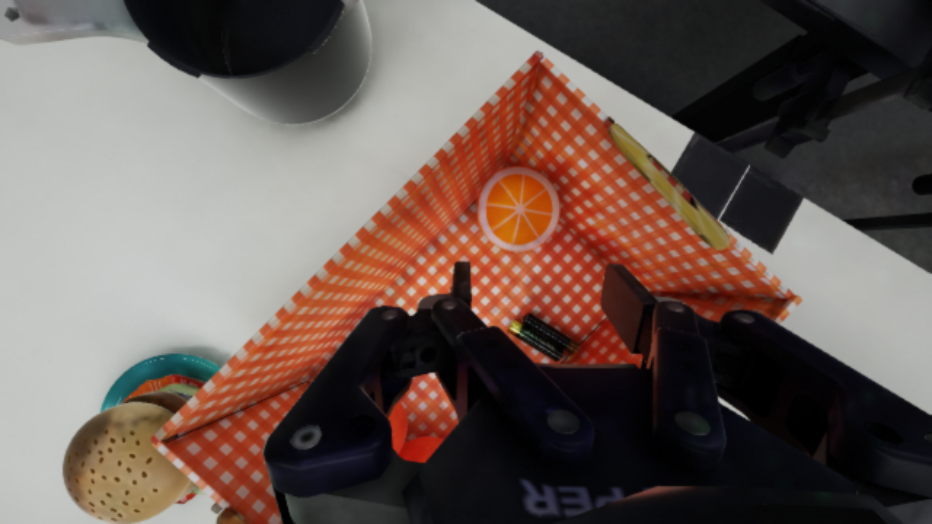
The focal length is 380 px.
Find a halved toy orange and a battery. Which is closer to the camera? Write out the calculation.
Halved toy orange: pixel (529, 217), depth ≈ 24.0 cm
Battery: pixel (561, 341), depth ≈ 27.4 cm
Compare the depths: 24.0 < 27.4
Closer to the camera: halved toy orange
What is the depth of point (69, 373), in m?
0.270
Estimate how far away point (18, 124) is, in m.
0.267
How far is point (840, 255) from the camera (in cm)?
29.9
